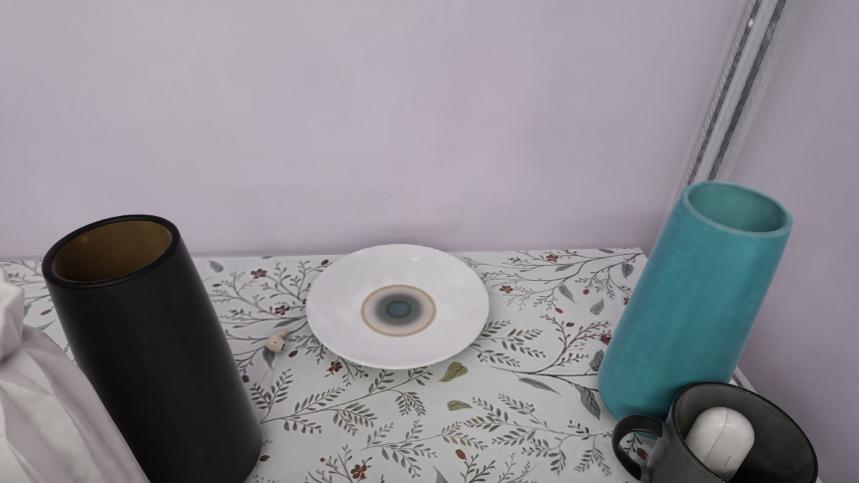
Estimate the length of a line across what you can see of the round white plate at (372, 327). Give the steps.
True size ≈ 19.5 cm
Opposite edges: (306, 306), (489, 306)
Size in pixels = 489 - 306 = 183 px
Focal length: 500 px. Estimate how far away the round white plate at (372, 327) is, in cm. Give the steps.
Depth = focal length · true size / size in pixels = 500 · 19.5 / 183 = 53.3 cm
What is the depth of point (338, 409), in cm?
45.6
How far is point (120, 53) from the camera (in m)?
0.496
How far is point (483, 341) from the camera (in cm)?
53.0
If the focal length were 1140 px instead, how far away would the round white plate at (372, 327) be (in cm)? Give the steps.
Depth = focal length · true size / size in pixels = 1140 · 19.5 / 183 = 121.5 cm
